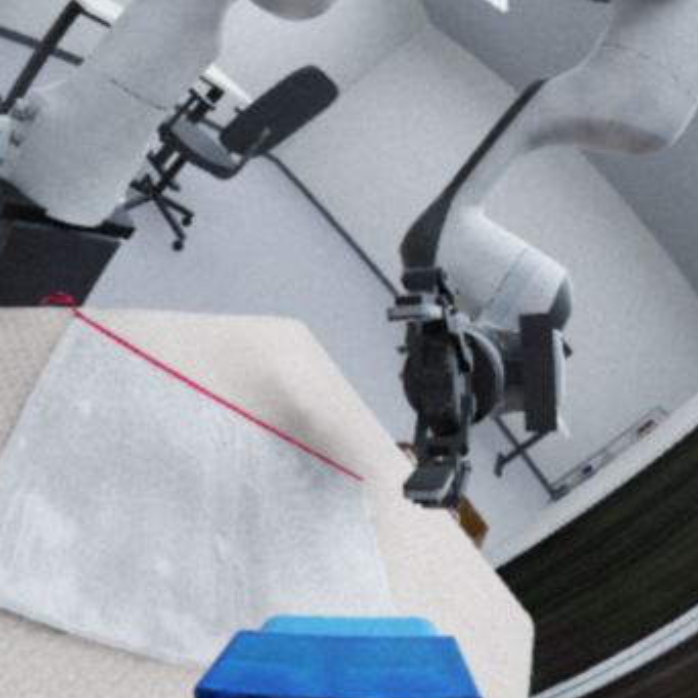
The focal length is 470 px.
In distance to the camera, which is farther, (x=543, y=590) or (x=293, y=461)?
(x=543, y=590)

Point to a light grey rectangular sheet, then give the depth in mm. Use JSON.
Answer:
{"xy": [191, 504], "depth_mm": 302}

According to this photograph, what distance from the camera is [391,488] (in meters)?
0.562

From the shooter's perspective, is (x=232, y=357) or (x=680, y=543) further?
(x=680, y=543)

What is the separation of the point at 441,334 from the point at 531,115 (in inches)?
9.78

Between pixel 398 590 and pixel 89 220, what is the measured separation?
49.1 cm

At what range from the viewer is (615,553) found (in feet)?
2.103

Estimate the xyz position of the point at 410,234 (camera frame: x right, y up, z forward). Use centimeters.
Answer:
(5.8, 11.3, 44.8)

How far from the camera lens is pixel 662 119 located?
306 millimetres

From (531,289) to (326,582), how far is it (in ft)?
1.019

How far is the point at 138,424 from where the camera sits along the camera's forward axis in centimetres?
31.8

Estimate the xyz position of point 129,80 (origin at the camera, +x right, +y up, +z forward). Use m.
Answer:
(-0.197, 0.250, 0.351)

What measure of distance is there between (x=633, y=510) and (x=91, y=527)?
2.588ft

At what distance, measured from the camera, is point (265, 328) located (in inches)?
23.99

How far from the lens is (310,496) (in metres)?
0.418

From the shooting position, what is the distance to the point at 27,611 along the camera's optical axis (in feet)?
0.538

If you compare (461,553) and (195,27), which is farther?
(461,553)

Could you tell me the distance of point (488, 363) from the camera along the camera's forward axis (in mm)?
323
